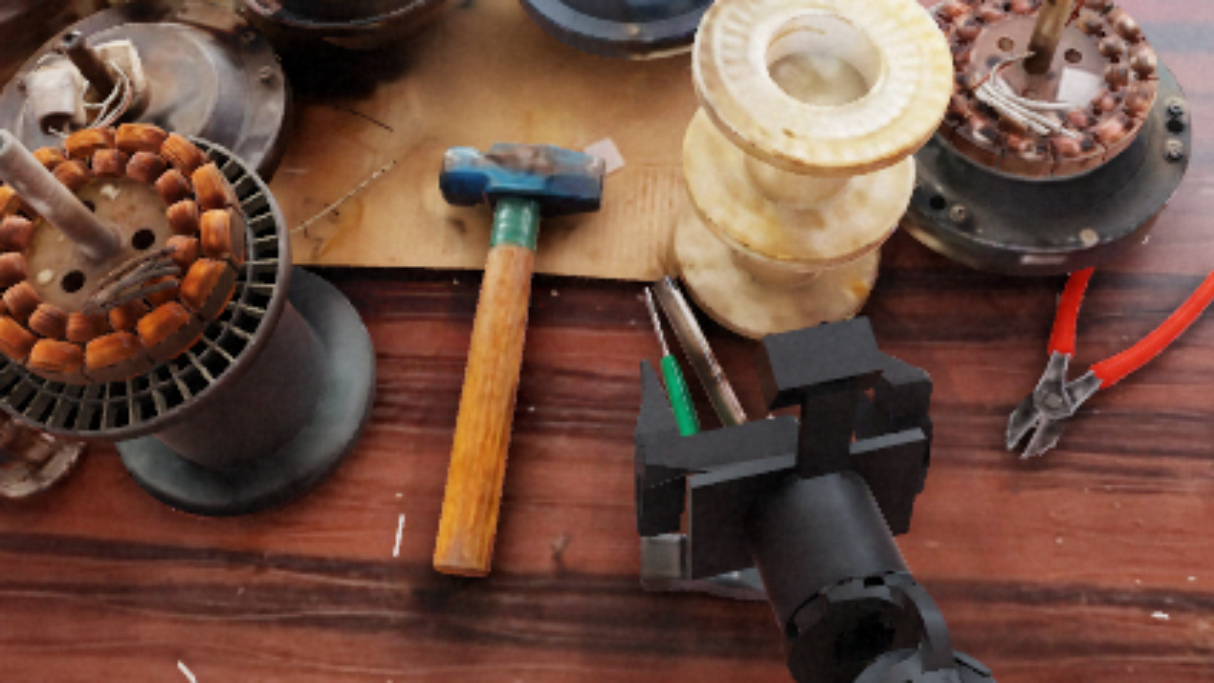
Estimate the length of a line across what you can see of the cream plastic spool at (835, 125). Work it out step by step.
Real span ~ 10.8 cm
Opposite edges: (692, 77), (916, 152)
Span in the image = sqrt((916 - 692)**2 + (152 - 77)**2) = 236 px
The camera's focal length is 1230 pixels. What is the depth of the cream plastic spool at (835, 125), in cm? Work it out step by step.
Distance = focal length * real span / span in the image = 1230 * 10.8 / 236 = 56.3 cm
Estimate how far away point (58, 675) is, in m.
0.659
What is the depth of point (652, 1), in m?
0.765
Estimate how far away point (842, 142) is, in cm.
55.4
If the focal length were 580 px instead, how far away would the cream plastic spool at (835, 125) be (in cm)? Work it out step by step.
Distance = focal length * real span / span in the image = 580 * 10.8 / 236 = 26.5 cm
